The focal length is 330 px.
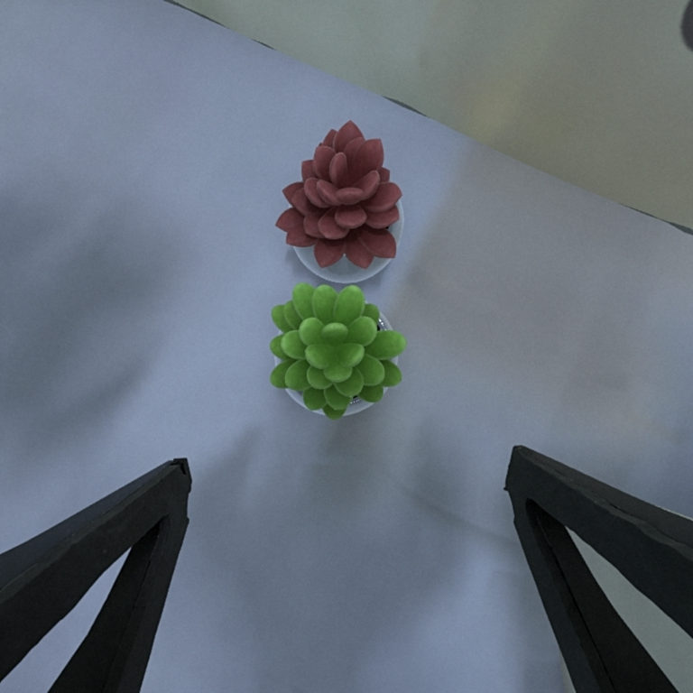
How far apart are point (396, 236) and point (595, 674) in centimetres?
16.5

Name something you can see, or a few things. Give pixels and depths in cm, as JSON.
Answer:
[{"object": "green succulent", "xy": [341, 376], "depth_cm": 12.7}, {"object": "red succulent", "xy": [344, 192], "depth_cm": 13.9}]

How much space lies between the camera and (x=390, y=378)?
152 mm

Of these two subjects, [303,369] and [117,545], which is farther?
[303,369]

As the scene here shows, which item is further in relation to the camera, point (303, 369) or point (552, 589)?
point (303, 369)

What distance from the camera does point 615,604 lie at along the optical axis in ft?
0.452

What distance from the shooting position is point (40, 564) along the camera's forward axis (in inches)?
1.97

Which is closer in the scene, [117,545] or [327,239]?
[117,545]

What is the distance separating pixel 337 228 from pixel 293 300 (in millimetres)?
40

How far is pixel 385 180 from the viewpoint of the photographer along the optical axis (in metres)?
0.156

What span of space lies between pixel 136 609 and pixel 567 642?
0.092 meters

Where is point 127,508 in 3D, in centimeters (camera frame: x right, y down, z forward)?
(-4.4, 3.3, 6.7)

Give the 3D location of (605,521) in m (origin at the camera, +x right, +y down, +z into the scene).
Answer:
(0.046, 0.031, 0.059)

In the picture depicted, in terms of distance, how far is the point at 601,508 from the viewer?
0.060m

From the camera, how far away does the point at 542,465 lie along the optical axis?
79 mm

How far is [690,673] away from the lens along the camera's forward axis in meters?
0.109

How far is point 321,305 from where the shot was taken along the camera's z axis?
14.4 centimetres
